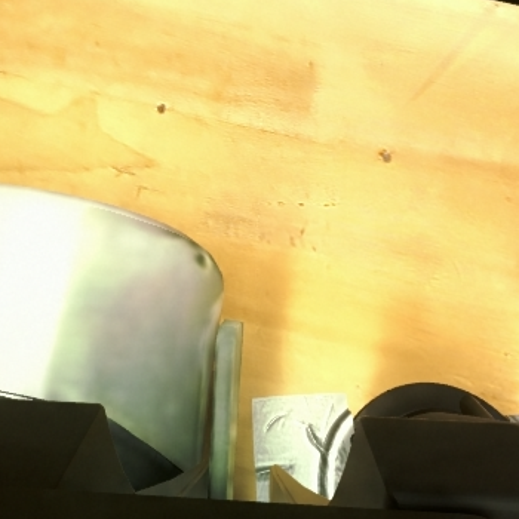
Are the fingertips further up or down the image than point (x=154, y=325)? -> Down
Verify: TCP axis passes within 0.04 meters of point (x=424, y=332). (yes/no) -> No
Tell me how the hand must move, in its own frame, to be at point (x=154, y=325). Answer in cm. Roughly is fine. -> Left: 3 centimeters, up: 5 centimeters and forward: 1 centimeter
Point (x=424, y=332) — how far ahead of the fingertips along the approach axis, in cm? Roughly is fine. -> 9 centimeters
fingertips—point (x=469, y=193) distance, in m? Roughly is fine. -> 0.20 meters
